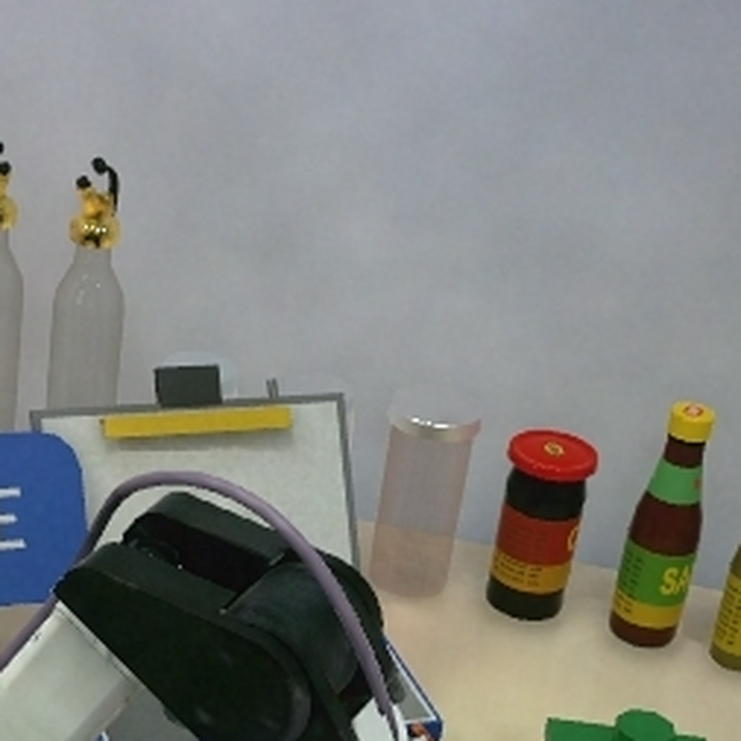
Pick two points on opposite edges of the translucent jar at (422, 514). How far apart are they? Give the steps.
True size ≈ 6.2 cm
Edge pixels: (378, 506), (459, 521)
Size in the image = √((459 - 378)² + (521 - 506)²) = 82 px
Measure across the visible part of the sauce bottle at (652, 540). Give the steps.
True size ≈ 5.1 cm
Edge pixels: (626, 534), (696, 551)
Size in the image = √((696 - 626)² + (551 - 534)²) = 72 px
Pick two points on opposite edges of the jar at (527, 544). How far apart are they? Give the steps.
True size ≈ 5.9 cm
Edge pixels: (495, 537), (573, 555)
Size in the image = √((573 - 495)² + (555 - 537)²) = 80 px
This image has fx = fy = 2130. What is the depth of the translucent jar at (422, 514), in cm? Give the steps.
Depth = focal length × true size / size in the image = 2130 × 6.2 / 82 = 161.0 cm
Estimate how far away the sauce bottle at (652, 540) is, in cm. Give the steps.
Depth = focal length × true size / size in the image = 2130 × 5.1 / 72 = 150.9 cm
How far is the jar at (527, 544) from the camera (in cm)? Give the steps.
Depth = focal length × true size / size in the image = 2130 × 5.9 / 80 = 157.1 cm
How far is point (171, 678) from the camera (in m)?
0.932
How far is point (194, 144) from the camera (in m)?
1.652
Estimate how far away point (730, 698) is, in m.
1.542
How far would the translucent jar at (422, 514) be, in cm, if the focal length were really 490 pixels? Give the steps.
Depth = focal length × true size / size in the image = 490 × 6.2 / 82 = 37.0 cm
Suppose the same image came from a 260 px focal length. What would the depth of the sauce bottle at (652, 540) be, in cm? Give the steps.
Depth = focal length × true size / size in the image = 260 × 5.1 / 72 = 18.4 cm
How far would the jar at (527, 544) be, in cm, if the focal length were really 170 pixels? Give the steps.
Depth = focal length × true size / size in the image = 170 × 5.9 / 80 = 12.5 cm
